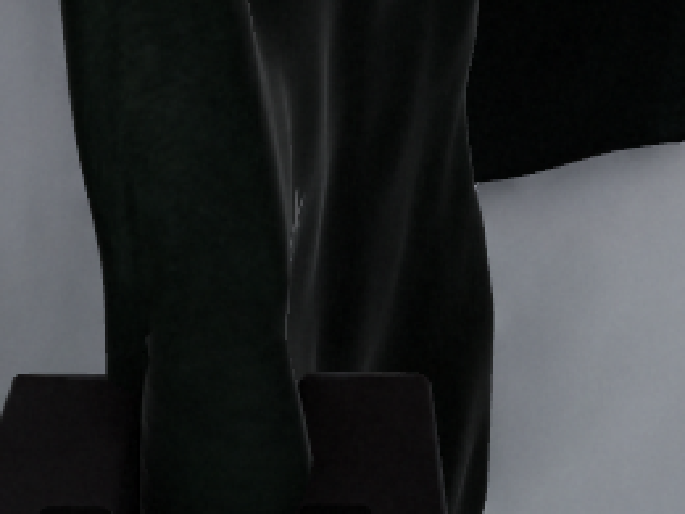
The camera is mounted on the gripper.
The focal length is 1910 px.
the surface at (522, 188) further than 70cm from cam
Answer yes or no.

No.

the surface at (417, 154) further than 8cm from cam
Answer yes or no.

Yes.

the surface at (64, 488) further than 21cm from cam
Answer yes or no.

No.

